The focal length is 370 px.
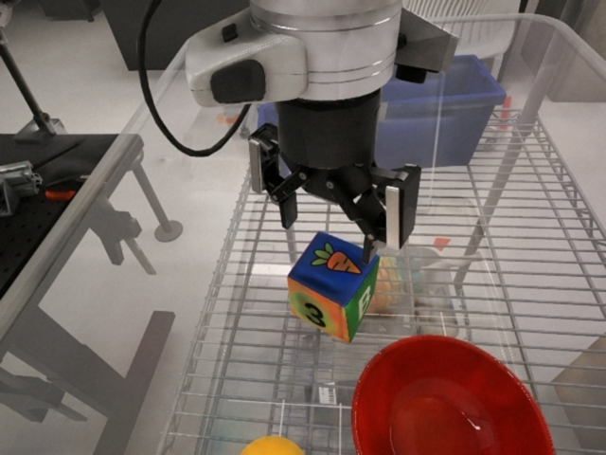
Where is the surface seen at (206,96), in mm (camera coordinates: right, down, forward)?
(-54, -74, 209)

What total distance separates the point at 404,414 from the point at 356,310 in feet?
0.356

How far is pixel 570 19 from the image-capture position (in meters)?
0.561

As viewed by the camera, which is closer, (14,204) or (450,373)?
(450,373)

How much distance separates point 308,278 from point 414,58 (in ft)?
0.748

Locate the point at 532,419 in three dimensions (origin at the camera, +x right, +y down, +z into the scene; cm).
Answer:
(19.2, 16.1, 31.0)

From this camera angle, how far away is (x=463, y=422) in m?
0.354

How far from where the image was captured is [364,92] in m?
0.216

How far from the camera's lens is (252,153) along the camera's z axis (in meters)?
0.318

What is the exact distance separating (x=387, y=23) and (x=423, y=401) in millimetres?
339

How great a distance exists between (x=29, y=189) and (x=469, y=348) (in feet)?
2.077

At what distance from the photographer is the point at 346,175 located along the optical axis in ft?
0.922

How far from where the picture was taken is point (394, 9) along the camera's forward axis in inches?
7.70

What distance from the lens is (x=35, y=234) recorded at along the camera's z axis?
0.518 meters

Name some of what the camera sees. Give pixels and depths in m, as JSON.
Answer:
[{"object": "colourful toy cube", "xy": [337, 283], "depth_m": 0.378}]

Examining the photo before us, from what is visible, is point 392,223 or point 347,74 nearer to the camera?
point 347,74

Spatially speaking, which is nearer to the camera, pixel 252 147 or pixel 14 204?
pixel 252 147

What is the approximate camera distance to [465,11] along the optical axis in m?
1.280
